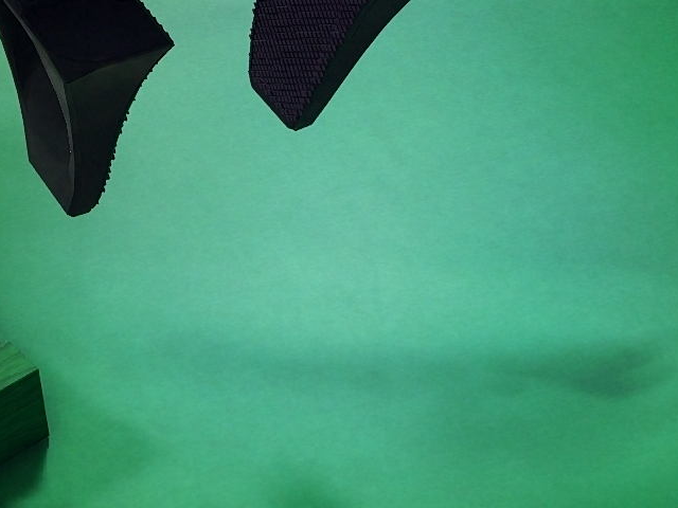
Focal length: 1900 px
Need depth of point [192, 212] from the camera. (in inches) 21.6 inches.
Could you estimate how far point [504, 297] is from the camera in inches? 21.0 inches.
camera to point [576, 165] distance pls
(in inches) 22.6 inches.
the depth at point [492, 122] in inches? 23.1 inches.
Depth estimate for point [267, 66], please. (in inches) 18.0 inches.
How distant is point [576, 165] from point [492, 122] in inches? 1.2 inches.
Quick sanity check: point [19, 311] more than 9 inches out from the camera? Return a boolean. True
